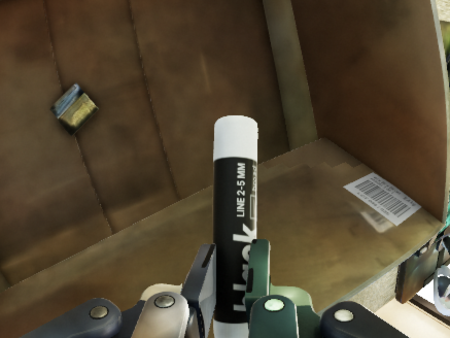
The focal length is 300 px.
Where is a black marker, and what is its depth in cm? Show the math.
Pixel: (235, 248)
Edges: (212, 230), (256, 230)
Apparent size = 256 - 212 = 44 px
Actual size ≈ 1.7 cm
Distance = focal length × actual size / apparent size = 300 × 1.7 / 44 = 11.6 cm
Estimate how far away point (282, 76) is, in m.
0.394
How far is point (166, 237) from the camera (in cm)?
25.4
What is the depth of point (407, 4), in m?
0.195
